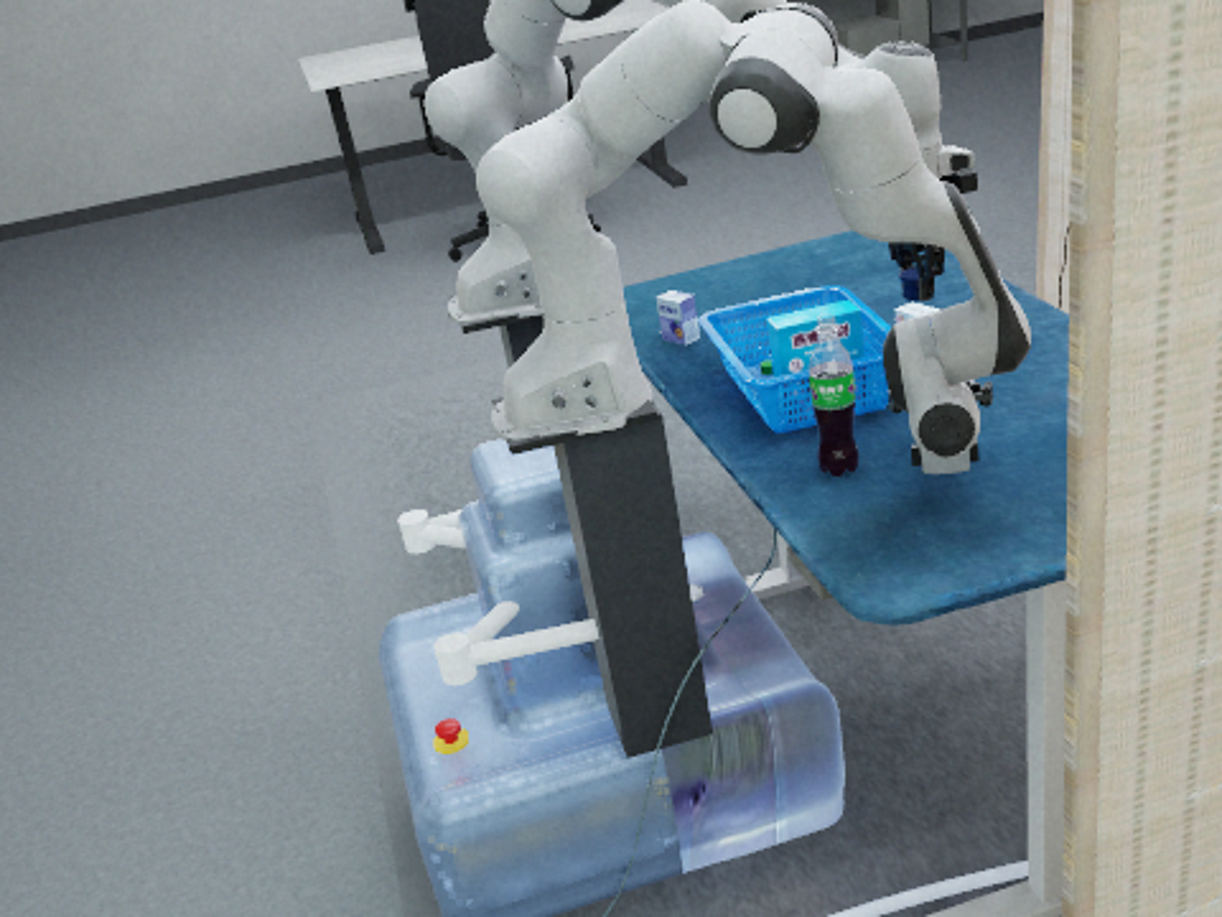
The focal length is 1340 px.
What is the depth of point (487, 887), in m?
2.11
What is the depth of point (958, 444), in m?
1.65
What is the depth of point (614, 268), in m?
1.75
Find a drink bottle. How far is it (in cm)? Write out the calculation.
Location: (823, 373)
Opposite edges: (827, 313), (838, 476)
Span in pixels = √((838 − 827)² + (476 − 313)²) = 163 px
Physical span ≈ 23.9 cm
Distance from the camera = focal length × physical span / span in pixels = 1340 × 23.9 / 163 = 196.5 cm
